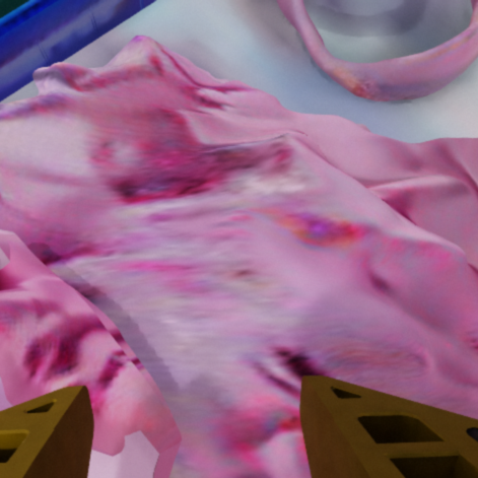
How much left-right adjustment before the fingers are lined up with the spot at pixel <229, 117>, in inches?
The left/right gap between the gripper fingers and the spot at pixel <229, 117> measures 0.9in to the right.
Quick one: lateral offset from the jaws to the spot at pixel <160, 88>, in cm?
The lateral move that lines the hand up with the spot at pixel <160, 88> is 2.0cm to the left.
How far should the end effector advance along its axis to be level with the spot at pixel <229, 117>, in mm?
Looking down the gripper's axis, the fingertips are behind the spot at pixel <229, 117> by 167mm.
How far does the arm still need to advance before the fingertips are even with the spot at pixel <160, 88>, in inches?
In the pointing direction, the distance still to close between the jaws and the spot at pixel <160, 88> is 7.8in.
